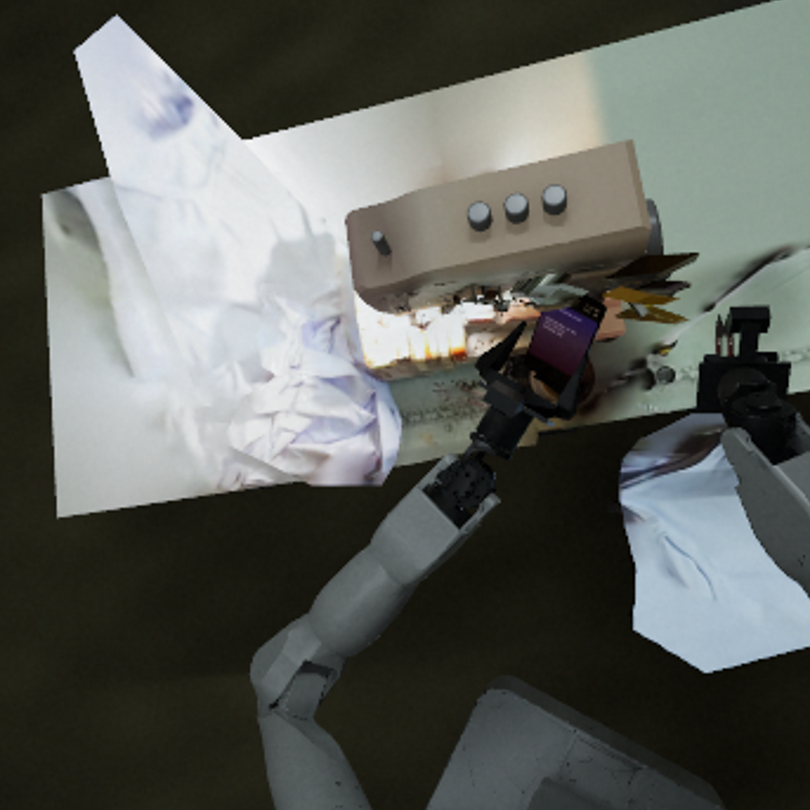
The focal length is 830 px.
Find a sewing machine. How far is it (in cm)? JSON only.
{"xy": [499, 225], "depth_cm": 90.9}
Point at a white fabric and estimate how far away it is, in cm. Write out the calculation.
Location: (294, 426)
Endpoints: (303, 481), (349, 285)
Apparent size = sqrt((349 - 303)**2 + (481 - 285)**2) = 201 px
Actual size ~ 30.5 cm
Distance = focal length * actual size / apparent size = 830 * 30.5 / 201 = 125.9 cm
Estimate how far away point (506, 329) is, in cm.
116.9
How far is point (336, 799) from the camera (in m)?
1.022
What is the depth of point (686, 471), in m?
1.277
